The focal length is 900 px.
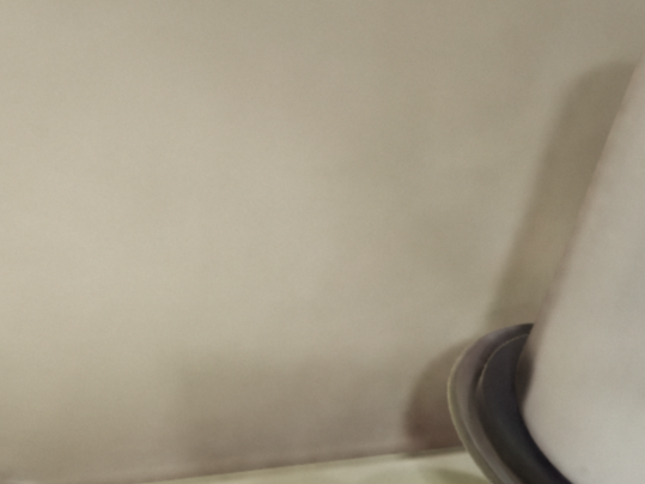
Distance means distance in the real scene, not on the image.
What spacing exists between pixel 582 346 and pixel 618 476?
3.8cm

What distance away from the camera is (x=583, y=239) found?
0.882ft

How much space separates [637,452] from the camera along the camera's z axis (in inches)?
9.82

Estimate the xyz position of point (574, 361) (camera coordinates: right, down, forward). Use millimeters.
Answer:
(75, 35, 264)

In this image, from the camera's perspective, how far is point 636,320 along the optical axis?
0.805 feet

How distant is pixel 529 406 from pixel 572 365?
0.025 m

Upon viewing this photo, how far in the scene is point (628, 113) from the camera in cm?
25.5

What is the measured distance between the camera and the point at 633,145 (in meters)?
0.249

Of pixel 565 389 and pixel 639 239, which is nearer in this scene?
pixel 639 239

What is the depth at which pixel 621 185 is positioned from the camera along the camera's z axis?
252 millimetres

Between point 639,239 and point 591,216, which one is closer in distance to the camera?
point 639,239

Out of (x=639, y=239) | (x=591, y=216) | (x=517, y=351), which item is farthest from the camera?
(x=517, y=351)

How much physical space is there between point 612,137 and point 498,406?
0.095m

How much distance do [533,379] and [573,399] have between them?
0.022 m

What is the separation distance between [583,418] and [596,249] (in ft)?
0.161

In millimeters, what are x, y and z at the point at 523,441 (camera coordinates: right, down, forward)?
(63, 63, 282)

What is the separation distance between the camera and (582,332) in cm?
26.2

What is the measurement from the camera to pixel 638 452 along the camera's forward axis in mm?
249

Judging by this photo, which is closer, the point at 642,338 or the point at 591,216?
the point at 642,338

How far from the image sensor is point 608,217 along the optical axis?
0.840ft

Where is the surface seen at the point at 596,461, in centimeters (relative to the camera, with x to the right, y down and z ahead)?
(7.9, 6.3, 25.8)

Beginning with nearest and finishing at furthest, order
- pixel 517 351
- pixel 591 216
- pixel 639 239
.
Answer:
1. pixel 639 239
2. pixel 591 216
3. pixel 517 351

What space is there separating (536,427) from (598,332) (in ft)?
0.132
